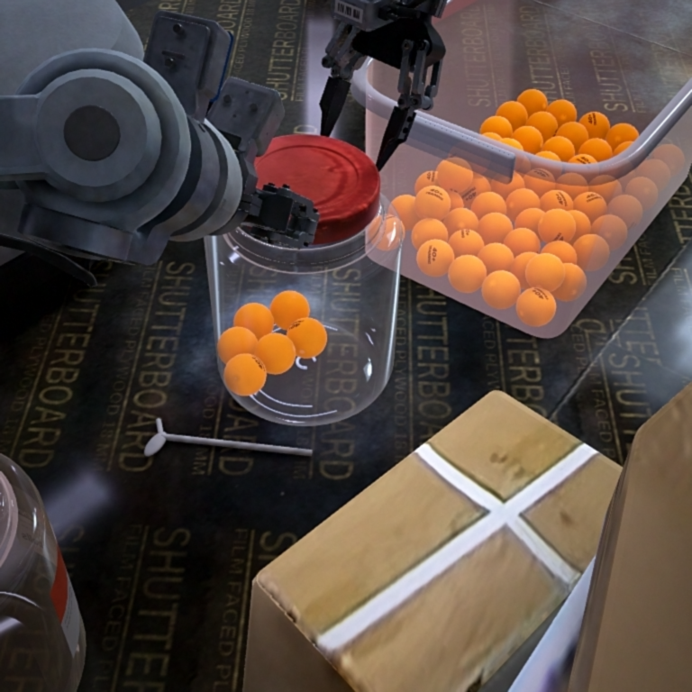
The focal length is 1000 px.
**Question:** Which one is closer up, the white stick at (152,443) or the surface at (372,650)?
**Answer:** the surface at (372,650)

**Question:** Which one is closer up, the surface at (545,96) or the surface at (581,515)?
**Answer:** the surface at (581,515)

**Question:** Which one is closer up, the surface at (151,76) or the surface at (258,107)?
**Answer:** the surface at (151,76)

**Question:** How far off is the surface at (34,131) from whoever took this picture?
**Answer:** 47.8 cm

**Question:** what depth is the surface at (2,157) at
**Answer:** 47.8 cm

